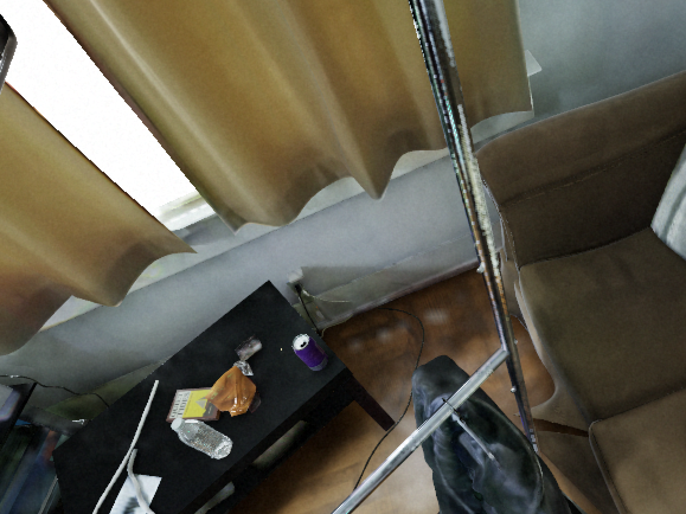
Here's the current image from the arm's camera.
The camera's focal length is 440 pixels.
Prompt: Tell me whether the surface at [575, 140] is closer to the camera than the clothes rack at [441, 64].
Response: No

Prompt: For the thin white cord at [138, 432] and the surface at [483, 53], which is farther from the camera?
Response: thin white cord at [138, 432]

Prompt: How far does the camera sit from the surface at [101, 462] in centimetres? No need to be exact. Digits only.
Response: 146

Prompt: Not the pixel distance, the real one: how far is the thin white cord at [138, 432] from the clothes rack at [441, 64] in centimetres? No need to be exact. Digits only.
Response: 148

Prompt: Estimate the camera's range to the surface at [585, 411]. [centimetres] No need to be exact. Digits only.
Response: 96

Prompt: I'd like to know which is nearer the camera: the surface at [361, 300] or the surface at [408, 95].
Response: surface at [408, 95]

